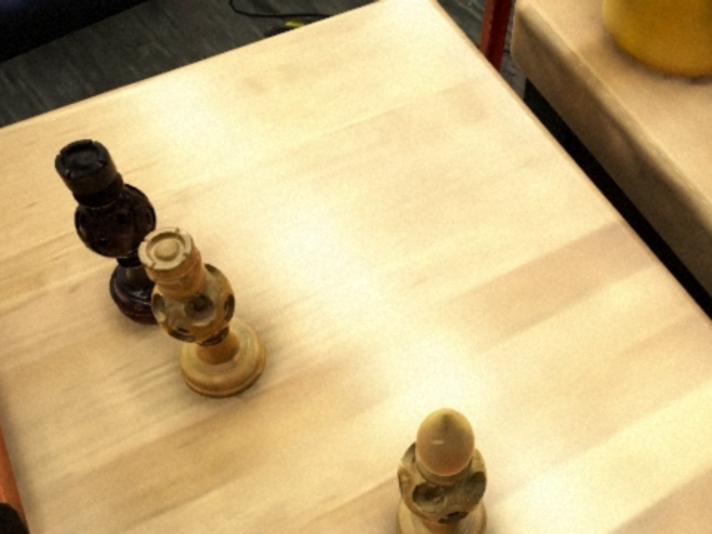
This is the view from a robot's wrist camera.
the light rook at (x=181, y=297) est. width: 24 mm.
